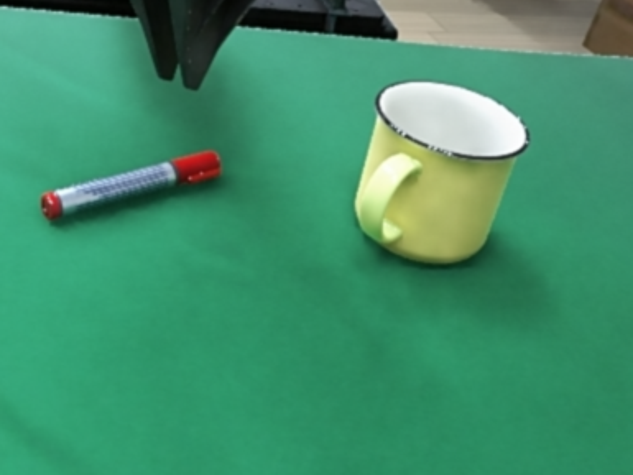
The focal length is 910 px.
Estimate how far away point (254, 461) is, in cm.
42.7
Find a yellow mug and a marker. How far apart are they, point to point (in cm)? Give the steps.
Yellow mug: pixel (466, 148), depth: about 61.0 cm
Marker: pixel (155, 181), depth: about 59.1 cm
Gap in the image plane: about 20.8 cm
Depth gap = 61.0 - 59.1 = 1.9 cm
Straight-line distance = sqrt(gap in the image plane^2 + depth gap^2) = sqrt(20.8^2 + 1.9^2) = 20.9 cm
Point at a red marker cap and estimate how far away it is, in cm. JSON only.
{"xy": [194, 168], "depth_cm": 60.8}
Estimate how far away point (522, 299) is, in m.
0.560
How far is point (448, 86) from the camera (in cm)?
60.2
